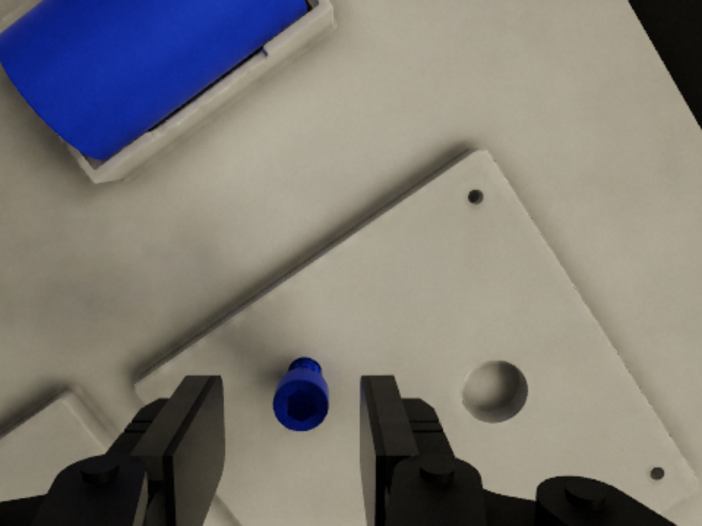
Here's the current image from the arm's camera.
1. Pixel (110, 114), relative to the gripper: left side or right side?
left
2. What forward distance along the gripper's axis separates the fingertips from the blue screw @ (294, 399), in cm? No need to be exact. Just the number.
2
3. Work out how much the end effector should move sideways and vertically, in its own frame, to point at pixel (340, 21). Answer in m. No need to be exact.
right by 0.01; up by 0.09
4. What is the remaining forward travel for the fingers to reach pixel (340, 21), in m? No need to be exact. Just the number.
0.04
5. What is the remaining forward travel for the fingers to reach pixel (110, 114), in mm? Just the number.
15
